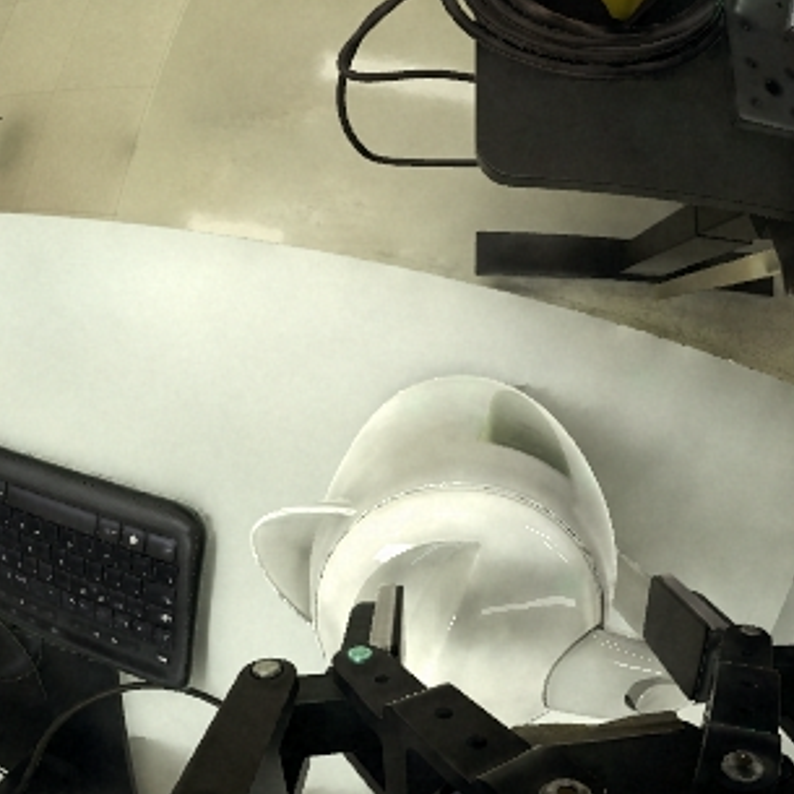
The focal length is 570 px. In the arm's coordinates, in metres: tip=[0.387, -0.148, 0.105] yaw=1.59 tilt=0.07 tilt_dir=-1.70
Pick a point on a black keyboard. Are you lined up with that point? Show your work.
Black keyboard: pixel (113, 579)
Where the gripper would land: (521, 577)
Gap right in the picture ≈ -0.294 m
Gap up in the picture ≈ -0.099 m
Picture right, in the arm's axes = (cos(yaw), sin(yaw)) = (cos(1.59), sin(1.59)) = (-0.019, 1.000)
Picture up, in the arm's axes = (-sin(yaw), cos(yaw)) = (-1.000, -0.019)
Move = gap right × picture right + gap up × picture up = -0.294 × (-0.019, 1.000) + (-0.099) × (-1.000, -0.019) = (0.105, -0.292) m
Target = tip + move = (0.387, -0.148) + (0.105, -0.292) = (0.492, -0.440) m
Distance to move = √(0.105² + (-0.292)²) = 0.310 m
Lined up (within 0.02 m)? 0.310 ≥ 0.02, so no
